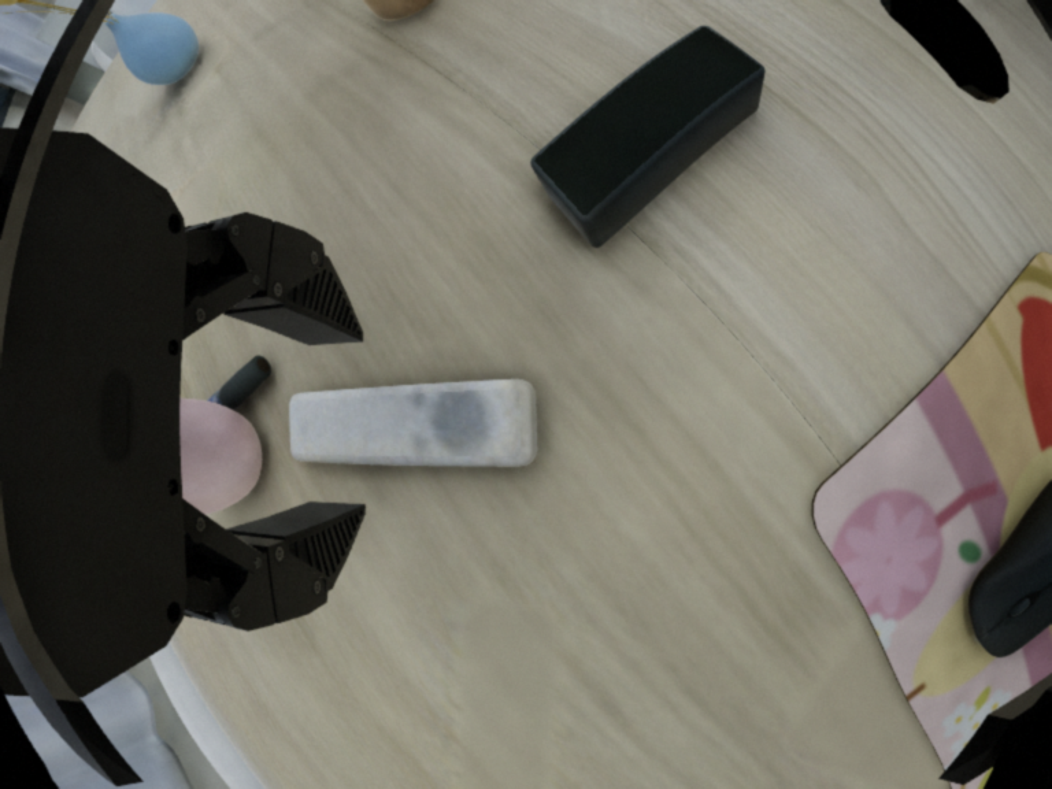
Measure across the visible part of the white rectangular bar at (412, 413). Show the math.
Physical span ≈ 3.8 cm
Opposite edges: (412, 385), (412, 465)
Span in pixels = 465 - 385 = 80 px
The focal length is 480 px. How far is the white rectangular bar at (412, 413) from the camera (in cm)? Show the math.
Depth = focal length · physical span / span in pixels = 480 · 3.8 / 80 = 22.8 cm
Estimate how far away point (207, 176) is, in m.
0.32
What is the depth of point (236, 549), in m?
0.10
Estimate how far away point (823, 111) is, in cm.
18.1
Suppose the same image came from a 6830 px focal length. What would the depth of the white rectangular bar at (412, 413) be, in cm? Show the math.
Depth = focal length · physical span / span in pixels = 6830 · 3.8 / 80 = 324.4 cm
